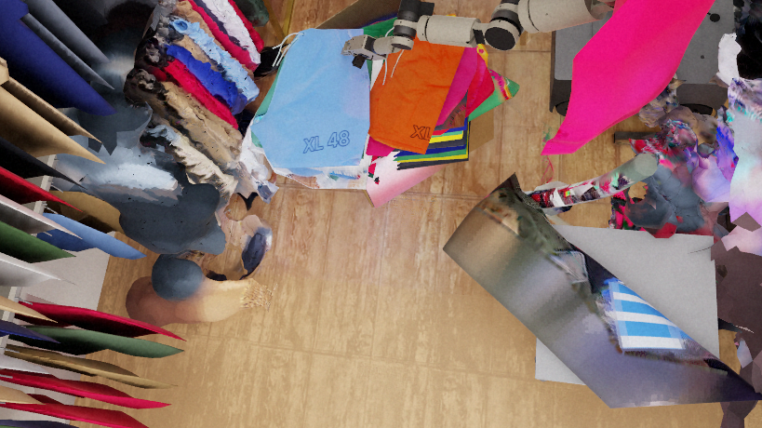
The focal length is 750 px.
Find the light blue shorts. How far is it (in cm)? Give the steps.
Location: (329, 102)
Endpoints: (271, 97), (369, 99)
Apparent size = sqrt((369 - 271)**2 + (99 - 97)**2) = 98 px
Real size ~ 28.6 cm
Distance from the camera = focal length * real size / apparent size = 750 * 28.6 / 98 = 218.9 cm
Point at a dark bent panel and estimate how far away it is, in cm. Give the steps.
Location: (506, 241)
Endpoints: (565, 364), (632, 290)
Apparent size = sqrt((632 - 565)**2 + (364 - 290)**2) = 100 px
Real size ~ 24.6 cm
Distance from the camera = focal length * real size / apparent size = 750 * 24.6 / 100 = 184.5 cm
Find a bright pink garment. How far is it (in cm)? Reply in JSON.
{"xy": [634, 80], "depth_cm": 144.9}
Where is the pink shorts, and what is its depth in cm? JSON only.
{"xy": [471, 56], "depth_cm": 211.5}
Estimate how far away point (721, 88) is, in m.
2.203
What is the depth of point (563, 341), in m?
1.836
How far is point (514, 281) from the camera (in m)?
1.920
